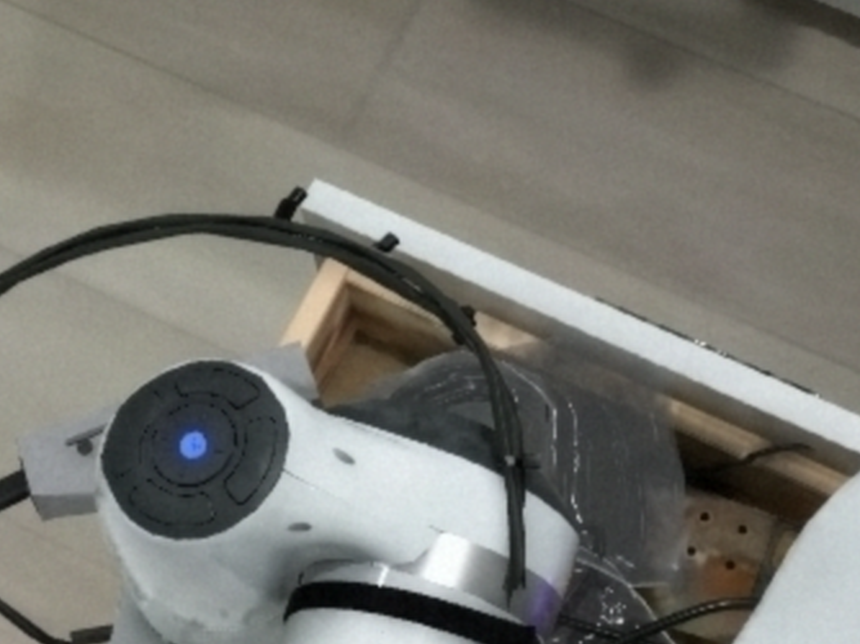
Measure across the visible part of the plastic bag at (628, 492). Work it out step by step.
Actual size ≈ 14.1 cm
Edge pixels: (573, 340), (662, 584)
Size in the image = sqrt((662 - 573)^2 + (584 - 340)^2) = 260 px
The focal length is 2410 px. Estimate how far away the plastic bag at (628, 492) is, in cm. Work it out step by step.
Depth = focal length * actual size / size in the image = 2410 * 14.1 / 260 = 130.7 cm
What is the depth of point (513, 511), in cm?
87.1
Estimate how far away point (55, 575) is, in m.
2.169
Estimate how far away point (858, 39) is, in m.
2.275
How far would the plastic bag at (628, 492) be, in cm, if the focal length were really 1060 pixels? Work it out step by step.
Depth = focal length * actual size / size in the image = 1060 * 14.1 / 260 = 57.5 cm
